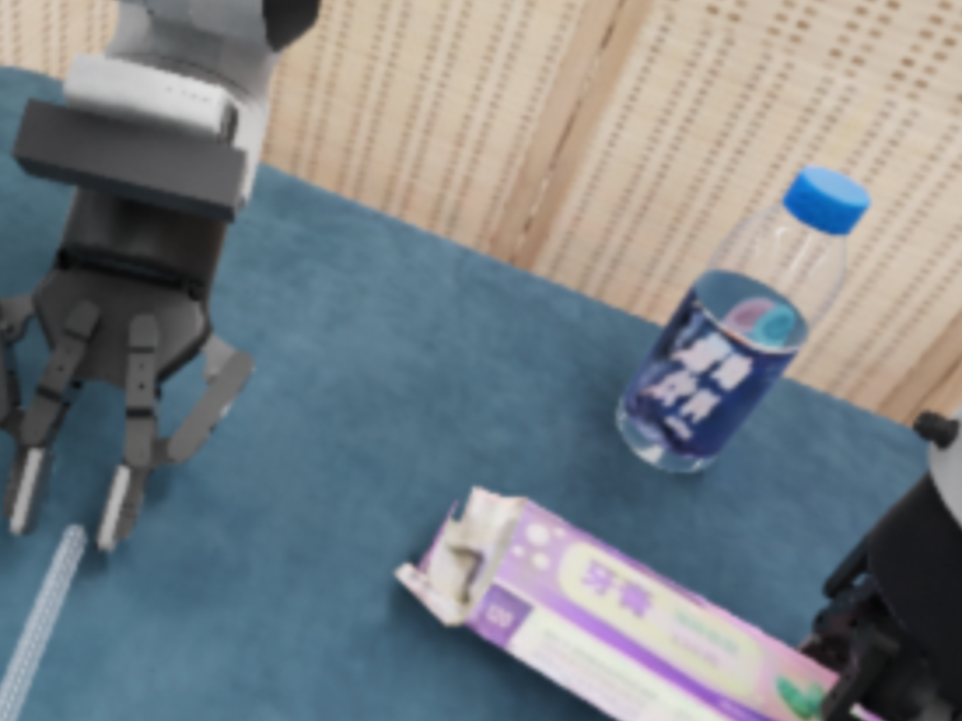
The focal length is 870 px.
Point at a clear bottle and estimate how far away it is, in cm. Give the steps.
Location: (701, 390)
Opposite edges: (678, 301), (783, 374)
Span in pixels = √((783 − 678)² + (374 − 301)²) = 128 px
True span ≈ 7.0 cm
Distance from the camera = focal length × true span ÷ span in pixels = 870 × 7.0 ÷ 128 = 47.6 cm
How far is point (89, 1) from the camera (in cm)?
101.0
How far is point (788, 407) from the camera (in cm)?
64.0
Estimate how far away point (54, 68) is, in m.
1.057
